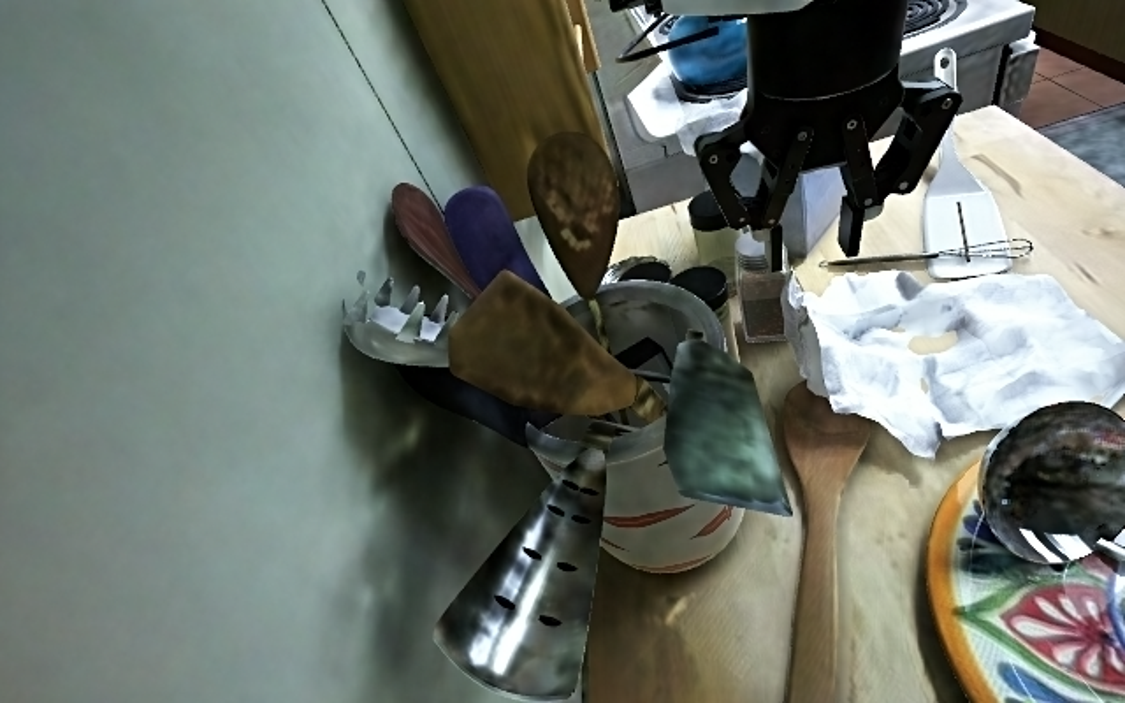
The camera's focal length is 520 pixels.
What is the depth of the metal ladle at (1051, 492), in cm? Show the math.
Actual span ≈ 9.5 cm
Endpoints: (1051, 404), (1051, 564)
Span in pixels = 564 − 404 = 160 px
Distance from the camera = focal length × actual span / span in pixels = 520 × 9.5 / 160 = 30.9 cm
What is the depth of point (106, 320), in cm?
12.6
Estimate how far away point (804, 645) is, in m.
0.328
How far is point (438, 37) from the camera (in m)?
0.349
